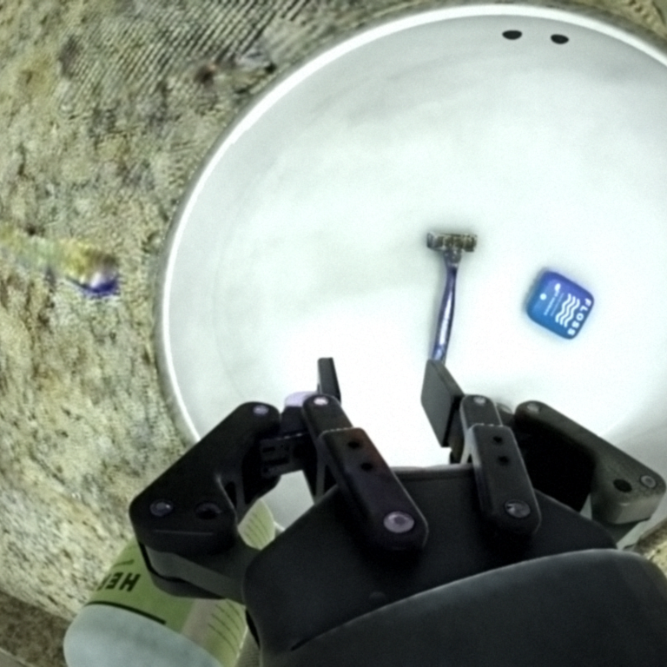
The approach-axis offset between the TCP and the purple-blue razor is 12.9 cm.
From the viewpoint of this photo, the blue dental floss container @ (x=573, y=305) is 27.0 cm away.
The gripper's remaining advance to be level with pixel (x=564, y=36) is 4.3 cm.
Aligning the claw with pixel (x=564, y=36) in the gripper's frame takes 11.4 cm to the right and 18.3 cm up.
